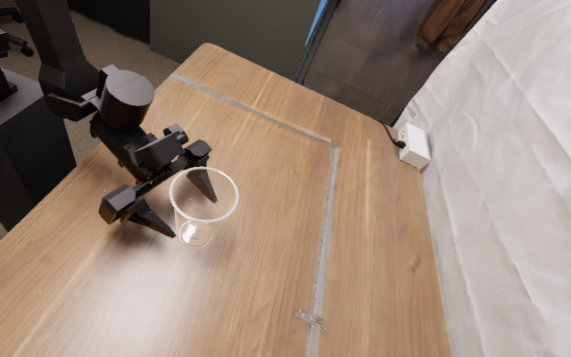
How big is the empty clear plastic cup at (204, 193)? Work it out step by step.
Real size ≈ 11.6 cm
Endpoints: (176, 231), (221, 171)
Size in pixels = √((221 − 176)² + (231 − 171)²) = 75 px
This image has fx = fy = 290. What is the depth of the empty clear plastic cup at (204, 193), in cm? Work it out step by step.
Depth = focal length × real size / size in pixels = 290 × 11.6 / 75 = 44.9 cm
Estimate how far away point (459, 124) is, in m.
0.762
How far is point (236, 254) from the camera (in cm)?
50.1
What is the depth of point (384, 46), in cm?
191.0
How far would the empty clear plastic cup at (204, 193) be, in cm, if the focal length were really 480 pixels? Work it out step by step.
Depth = focal length × real size / size in pixels = 480 × 11.6 / 75 = 74.2 cm
